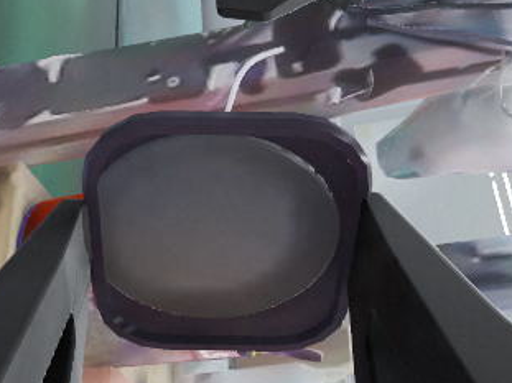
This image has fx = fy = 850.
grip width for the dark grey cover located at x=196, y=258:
4 cm.
